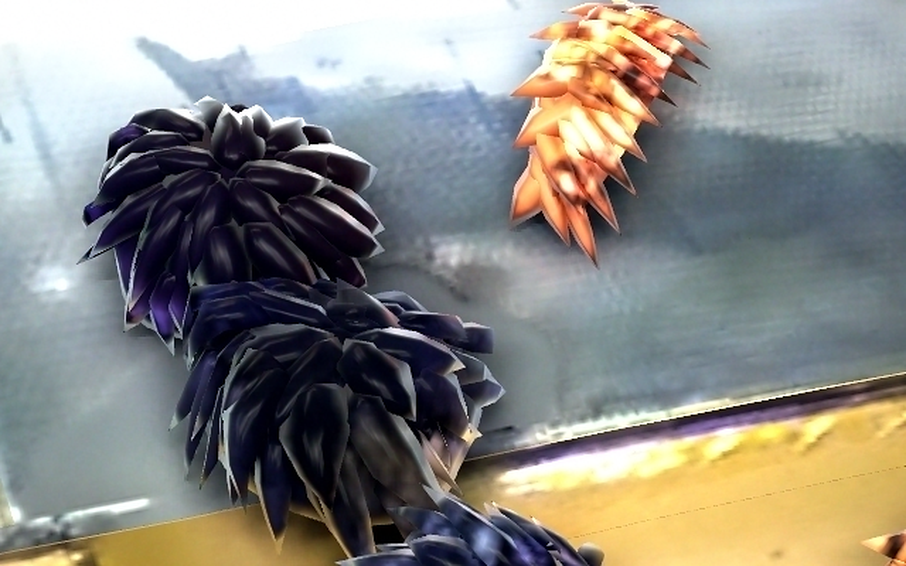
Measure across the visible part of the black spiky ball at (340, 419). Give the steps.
Physical span ≈ 5.9 cm
Edge pixels: (179, 399), (475, 437)
Span in pixels = √((475 - 179)² + (437 - 399)²) = 298 px
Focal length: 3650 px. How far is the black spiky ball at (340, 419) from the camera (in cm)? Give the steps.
Depth = focal length × physical span / span in pixels = 3650 × 5.9 / 298 = 72.3 cm
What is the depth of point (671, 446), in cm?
74.6
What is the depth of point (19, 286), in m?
0.76
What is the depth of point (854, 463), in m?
0.74
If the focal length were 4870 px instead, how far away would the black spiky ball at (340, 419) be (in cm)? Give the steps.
Depth = focal length × physical span / span in pixels = 4870 × 5.9 / 298 = 96.4 cm
